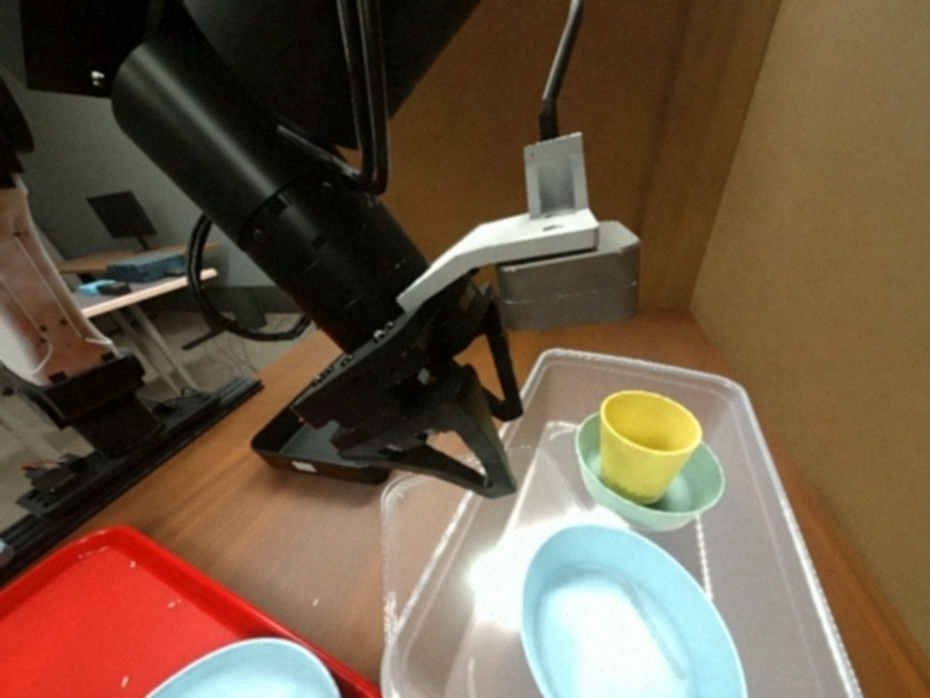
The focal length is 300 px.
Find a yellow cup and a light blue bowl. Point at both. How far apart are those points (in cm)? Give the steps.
Yellow cup: at (638, 461), depth ≈ 24.7 cm
Light blue bowl: at (592, 591), depth ≈ 23.2 cm
Offset in the image plane ≈ 10.5 cm
Depth offset = 24.7 - 23.2 = 1.5 cm
Straight-line distance = sqrt(offset in the image plane^2 + depth offset^2) = sqrt(10.5^2 + 1.5^2) = 10.6 cm
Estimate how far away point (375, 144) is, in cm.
7.4
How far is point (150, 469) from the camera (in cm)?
40.4
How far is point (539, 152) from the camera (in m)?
0.11
